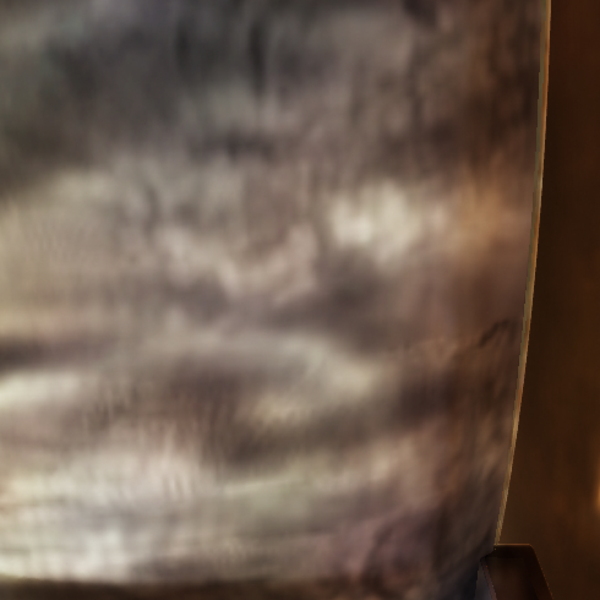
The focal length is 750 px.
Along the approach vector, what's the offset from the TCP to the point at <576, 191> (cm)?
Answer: approx. 0.7 cm
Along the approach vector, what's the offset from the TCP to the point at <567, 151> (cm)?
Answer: approx. 1.0 cm
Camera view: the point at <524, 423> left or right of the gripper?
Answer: right
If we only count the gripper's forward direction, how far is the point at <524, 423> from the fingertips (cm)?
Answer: approx. 0.7 cm
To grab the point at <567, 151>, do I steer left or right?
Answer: right
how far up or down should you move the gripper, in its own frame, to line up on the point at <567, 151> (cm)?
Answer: up 5.4 cm
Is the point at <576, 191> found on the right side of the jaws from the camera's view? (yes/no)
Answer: yes
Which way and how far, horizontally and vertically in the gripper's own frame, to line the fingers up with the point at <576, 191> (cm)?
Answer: right 5.0 cm, up 5.0 cm
